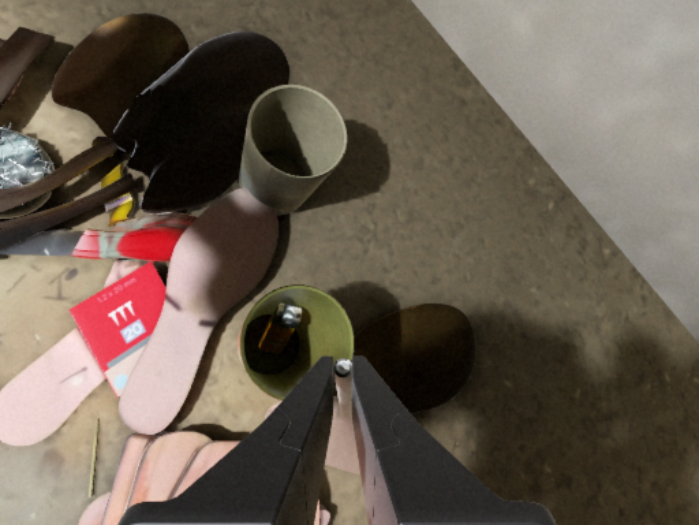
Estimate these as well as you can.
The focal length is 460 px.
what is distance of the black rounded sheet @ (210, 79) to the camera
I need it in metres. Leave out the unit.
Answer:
0.398
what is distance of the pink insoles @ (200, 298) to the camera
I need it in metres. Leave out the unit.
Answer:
0.376
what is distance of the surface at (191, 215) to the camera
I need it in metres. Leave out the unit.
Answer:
0.393
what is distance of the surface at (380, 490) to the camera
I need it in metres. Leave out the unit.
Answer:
0.095
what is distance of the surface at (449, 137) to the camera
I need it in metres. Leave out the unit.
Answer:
0.512
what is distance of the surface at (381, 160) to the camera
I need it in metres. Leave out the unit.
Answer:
0.478
